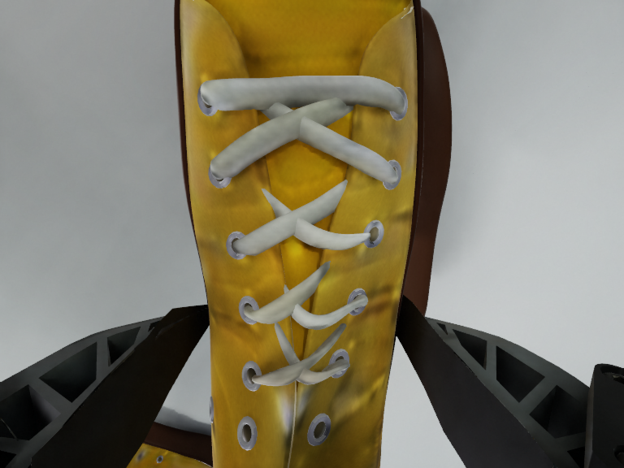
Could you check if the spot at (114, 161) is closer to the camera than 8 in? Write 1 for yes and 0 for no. 0
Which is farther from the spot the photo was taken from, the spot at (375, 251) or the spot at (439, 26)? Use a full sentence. Given the spot at (375, 251) and the spot at (439, 26), the farther one from the lens is the spot at (439, 26).
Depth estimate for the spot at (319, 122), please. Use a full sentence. Judging by eye, the spot at (319, 122) is 2.9 in from the camera.
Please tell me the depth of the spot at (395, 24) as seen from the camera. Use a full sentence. The estimated depth of the spot at (395, 24) from the camera is 3.0 in.
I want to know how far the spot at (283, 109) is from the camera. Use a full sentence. In camera coordinates, the spot at (283, 109) has a depth of 2.9 in.
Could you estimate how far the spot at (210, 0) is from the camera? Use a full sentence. The z-distance from the camera to the spot at (210, 0) is 2.9 in.
